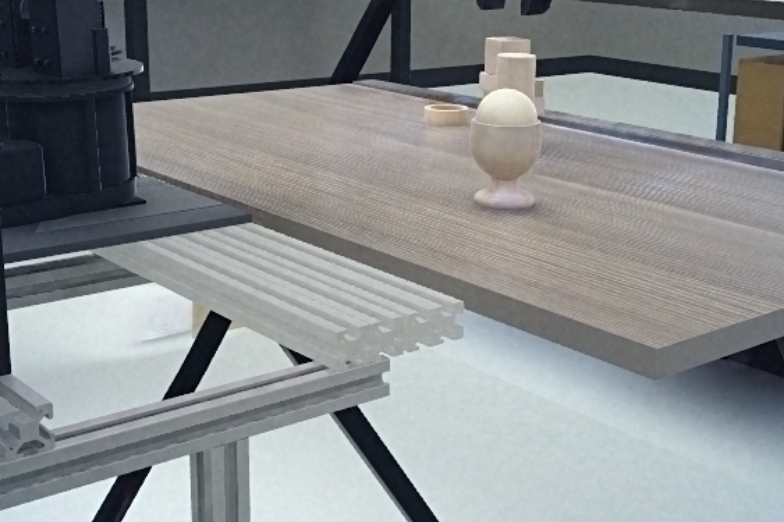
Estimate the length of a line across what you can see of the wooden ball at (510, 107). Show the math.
Real size ≈ 3.8 cm
Edge pixels: (477, 107), (534, 107)
Size in pixels = 534 − 477 = 57 px
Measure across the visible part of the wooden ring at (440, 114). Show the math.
Real size ≈ 4.0 cm
Edge pixels: (425, 115), (467, 115)
Size in pixels = 467 − 425 = 42 px
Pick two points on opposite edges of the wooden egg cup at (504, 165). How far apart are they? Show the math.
Real size ≈ 5.8 cm
Edge pixels: (502, 209), (506, 125)
Size in pixels = √((506 − 502)² + (209 − 125)²) = 84 px
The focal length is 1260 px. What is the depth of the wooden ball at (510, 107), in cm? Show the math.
Depth = focal length × real size ÷ size in pixels = 1260 × 3.8 ÷ 57 = 84.0 cm
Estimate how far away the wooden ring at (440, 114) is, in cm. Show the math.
Depth = focal length × real size ÷ size in pixels = 1260 × 4.0 ÷ 42 = 120.0 cm
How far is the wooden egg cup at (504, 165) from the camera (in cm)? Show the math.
Depth = focal length × real size ÷ size in pixels = 1260 × 5.8 ÷ 84 = 87.0 cm
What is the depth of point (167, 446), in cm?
54.1
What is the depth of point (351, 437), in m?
1.517
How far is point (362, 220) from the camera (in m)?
0.818
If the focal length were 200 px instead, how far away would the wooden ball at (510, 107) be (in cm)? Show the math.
Depth = focal length × real size ÷ size in pixels = 200 × 3.8 ÷ 57 = 13.3 cm
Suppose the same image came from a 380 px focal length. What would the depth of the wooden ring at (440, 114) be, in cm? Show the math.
Depth = focal length × real size ÷ size in pixels = 380 × 4.0 ÷ 42 = 36.2 cm
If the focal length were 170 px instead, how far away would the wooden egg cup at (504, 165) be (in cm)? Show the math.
Depth = focal length × real size ÷ size in pixels = 170 × 5.8 ÷ 84 = 11.7 cm
